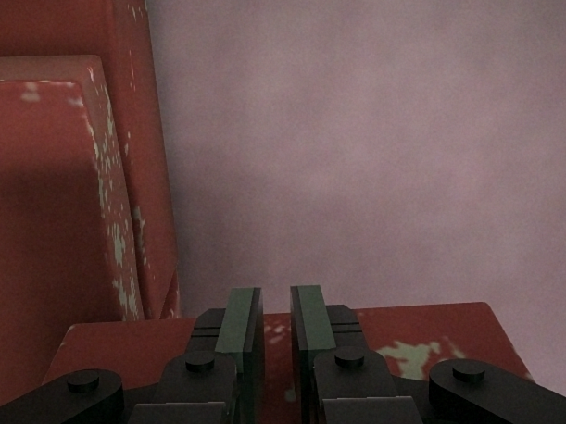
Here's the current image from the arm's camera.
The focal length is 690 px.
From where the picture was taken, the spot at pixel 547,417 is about 4 inches away.
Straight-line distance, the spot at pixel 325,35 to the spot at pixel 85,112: 5 inches.
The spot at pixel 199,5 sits 11 inches from the camera.
